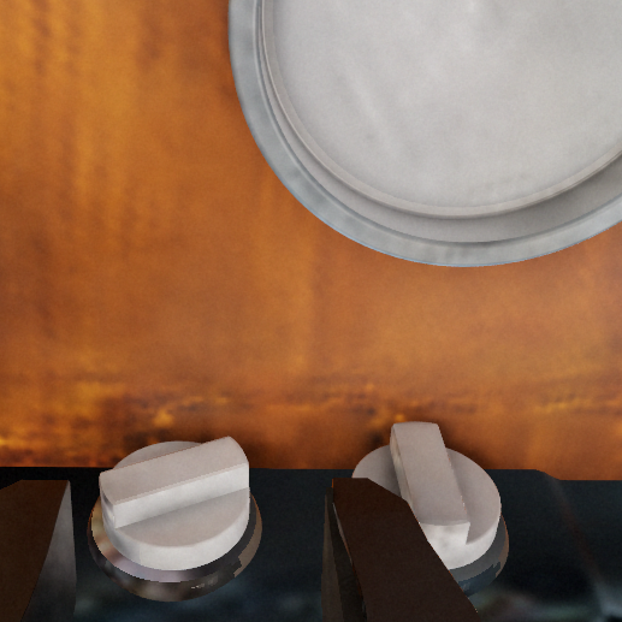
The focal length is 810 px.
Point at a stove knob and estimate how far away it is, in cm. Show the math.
Pixel: (182, 495)
Endpoints: (102, 511), (248, 499)
Apparent size = √((248 - 102)² + (511 - 499)²) = 146 px
Physical size ≈ 2.7 cm
Depth = focal length · physical size / apparent size = 810 · 2.7 / 146 = 15.0 cm
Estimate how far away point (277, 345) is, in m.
0.160
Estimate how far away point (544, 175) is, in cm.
11.5
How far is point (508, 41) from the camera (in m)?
0.106
